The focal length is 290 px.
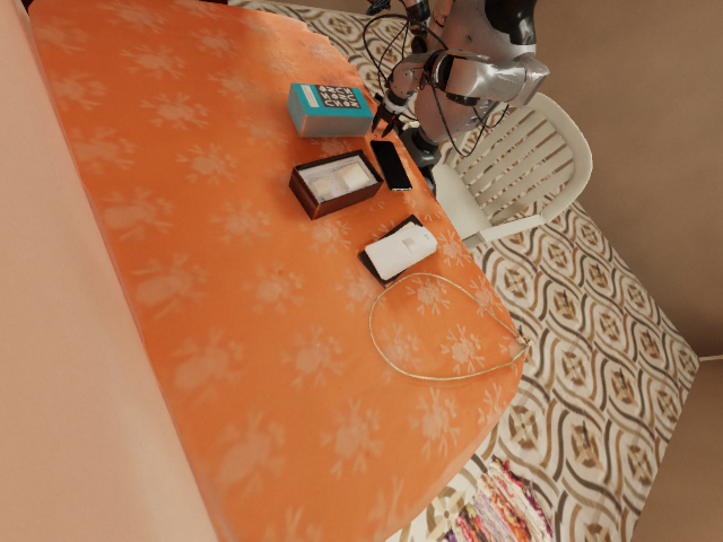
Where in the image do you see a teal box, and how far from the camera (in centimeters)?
(324, 113), 66.9 centimeters

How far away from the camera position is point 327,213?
63.0 centimetres

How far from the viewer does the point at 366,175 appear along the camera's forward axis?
26.31 inches

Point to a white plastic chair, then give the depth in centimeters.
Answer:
[461,219], 130.0 centimeters

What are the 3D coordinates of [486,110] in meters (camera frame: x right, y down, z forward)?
(0.318, -0.410, 0.742)

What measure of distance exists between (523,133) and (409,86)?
0.800 m

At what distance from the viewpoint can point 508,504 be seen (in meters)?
1.313

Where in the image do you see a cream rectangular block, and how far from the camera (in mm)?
(356, 176), 655 mm

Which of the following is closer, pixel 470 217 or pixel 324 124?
pixel 324 124

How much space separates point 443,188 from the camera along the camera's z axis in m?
1.343

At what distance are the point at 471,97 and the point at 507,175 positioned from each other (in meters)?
0.889

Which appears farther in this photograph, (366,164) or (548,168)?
(548,168)

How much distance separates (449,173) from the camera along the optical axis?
1404 mm

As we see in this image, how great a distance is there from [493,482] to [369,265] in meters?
1.333

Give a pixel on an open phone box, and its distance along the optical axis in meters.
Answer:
(305, 201), 0.600 meters

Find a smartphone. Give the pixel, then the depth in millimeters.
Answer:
(393, 168), 764 millimeters

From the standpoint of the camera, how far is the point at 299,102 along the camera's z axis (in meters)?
0.654

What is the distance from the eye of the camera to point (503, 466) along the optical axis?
1373 millimetres

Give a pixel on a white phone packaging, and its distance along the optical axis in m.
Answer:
(414, 250), 0.660 m

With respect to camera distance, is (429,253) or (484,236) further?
(484,236)

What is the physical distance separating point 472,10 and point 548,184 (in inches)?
30.81

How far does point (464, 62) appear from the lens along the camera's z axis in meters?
0.476

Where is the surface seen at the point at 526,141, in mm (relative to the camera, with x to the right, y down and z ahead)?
(673, -526, 1186)
